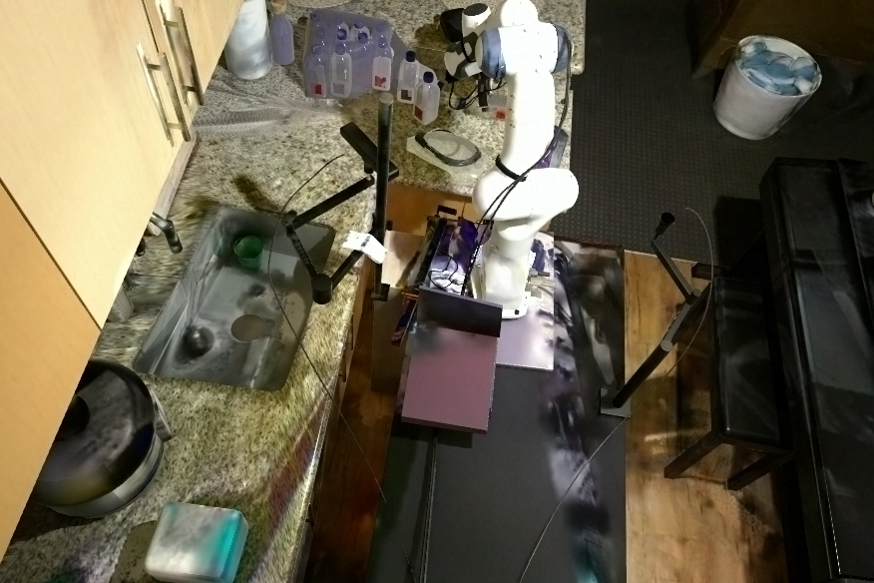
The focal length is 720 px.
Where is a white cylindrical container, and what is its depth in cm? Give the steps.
Pixel: (769, 69)
Edges: (741, 137), (790, 41)
Apparent size = √((790 − 741)² + (137 − 41)²) = 108 px
Real size ≈ 51.0 cm
Distance from the camera = focal length × real size / apparent size = 720 × 51.0 / 108 = 340.0 cm
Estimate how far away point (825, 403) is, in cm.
199.6
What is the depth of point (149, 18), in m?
1.121
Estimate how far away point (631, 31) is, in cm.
388.7
